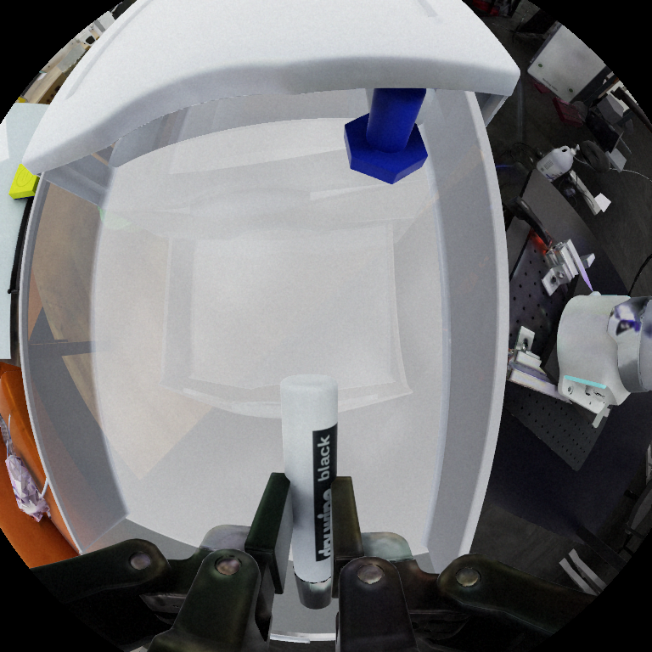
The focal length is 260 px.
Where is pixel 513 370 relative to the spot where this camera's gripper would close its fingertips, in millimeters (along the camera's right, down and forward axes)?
(257, 0, 212)

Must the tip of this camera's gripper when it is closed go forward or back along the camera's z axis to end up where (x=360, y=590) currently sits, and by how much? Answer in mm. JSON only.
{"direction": "back", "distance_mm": 49}

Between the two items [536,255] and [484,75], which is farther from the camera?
[536,255]

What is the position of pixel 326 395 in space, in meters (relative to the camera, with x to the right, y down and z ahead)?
(0.000, 0.019, 0.072)

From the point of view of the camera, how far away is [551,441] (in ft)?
1.095

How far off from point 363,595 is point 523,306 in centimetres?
44.3

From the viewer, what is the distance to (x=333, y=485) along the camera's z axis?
0.238 ft

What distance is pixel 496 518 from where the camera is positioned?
1.041 metres

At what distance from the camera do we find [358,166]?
12.5 cm

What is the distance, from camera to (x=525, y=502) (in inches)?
13.59

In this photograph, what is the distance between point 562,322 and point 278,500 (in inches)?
16.28

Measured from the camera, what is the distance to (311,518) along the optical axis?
2.80 inches

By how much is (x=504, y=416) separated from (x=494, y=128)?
1671mm

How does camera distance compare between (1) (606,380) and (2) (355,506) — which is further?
(1) (606,380)

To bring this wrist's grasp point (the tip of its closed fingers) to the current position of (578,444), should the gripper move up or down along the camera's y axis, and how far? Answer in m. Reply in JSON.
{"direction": "down", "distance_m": 0.188}

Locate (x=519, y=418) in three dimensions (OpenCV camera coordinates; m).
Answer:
(0.319, 0.154, 0.336)

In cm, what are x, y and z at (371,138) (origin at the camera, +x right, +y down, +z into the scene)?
(2.3, -9.7, 11.2)

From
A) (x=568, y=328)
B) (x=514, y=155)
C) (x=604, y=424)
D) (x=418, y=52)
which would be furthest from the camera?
(x=514, y=155)

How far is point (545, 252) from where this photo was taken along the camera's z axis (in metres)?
0.333

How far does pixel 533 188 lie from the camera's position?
34.2 centimetres

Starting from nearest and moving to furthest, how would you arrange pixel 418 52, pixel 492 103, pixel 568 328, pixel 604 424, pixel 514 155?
pixel 418 52 < pixel 492 103 < pixel 568 328 < pixel 604 424 < pixel 514 155

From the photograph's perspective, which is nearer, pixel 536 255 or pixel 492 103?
pixel 492 103

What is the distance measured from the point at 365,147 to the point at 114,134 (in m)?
0.123

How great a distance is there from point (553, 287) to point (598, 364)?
0.165 m

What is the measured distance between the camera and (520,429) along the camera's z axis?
0.346 metres

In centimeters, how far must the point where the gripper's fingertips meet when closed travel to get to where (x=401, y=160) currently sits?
15.9

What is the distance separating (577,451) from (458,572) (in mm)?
629
